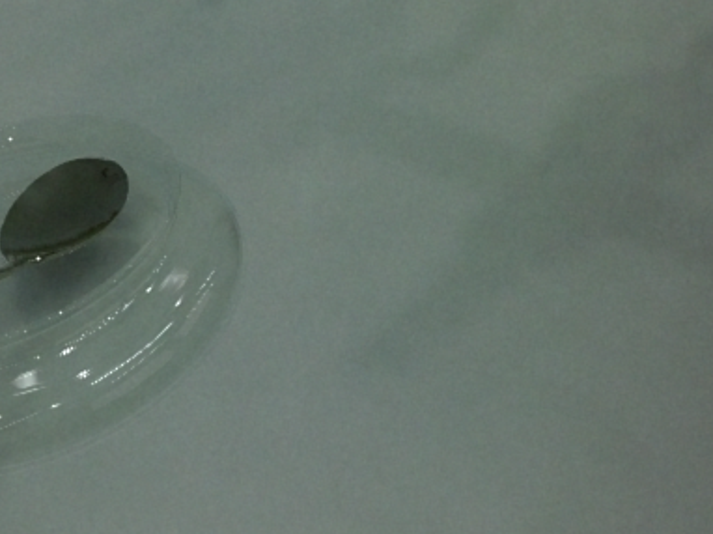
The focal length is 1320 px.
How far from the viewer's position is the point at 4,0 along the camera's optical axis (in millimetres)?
392

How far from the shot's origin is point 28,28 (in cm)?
37.2

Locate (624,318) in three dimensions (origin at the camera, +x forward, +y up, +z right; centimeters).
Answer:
(22.8, -0.9, 4.5)

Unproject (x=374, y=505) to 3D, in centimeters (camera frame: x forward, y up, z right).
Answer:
(20.4, -3.7, 0.3)

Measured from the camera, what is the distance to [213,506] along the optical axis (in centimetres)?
21.0

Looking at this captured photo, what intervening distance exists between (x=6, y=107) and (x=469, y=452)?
18.1cm

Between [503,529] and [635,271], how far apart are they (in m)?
0.062

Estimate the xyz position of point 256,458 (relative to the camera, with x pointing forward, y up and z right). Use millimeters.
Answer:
(217, -32, -16)

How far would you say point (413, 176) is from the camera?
10.81 inches

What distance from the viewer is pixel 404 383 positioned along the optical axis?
225mm

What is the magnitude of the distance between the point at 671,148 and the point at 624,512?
95 millimetres

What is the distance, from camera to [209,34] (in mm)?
346

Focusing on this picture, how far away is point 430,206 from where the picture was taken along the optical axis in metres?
0.265

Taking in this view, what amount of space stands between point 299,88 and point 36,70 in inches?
3.23

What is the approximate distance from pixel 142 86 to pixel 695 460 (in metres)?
0.182

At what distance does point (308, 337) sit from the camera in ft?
0.785

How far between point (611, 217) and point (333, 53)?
100 millimetres

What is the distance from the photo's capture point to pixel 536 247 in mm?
248
